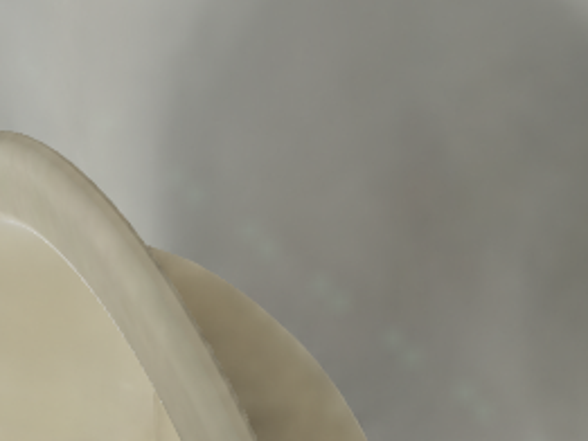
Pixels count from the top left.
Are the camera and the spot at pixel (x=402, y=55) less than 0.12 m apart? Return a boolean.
False

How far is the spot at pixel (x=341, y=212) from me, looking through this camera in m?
0.206

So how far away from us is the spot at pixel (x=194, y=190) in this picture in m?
0.249

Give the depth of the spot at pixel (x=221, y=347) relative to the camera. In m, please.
0.125

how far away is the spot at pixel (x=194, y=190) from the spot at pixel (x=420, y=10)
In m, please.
0.092

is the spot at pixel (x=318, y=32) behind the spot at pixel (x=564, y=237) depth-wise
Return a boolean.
True

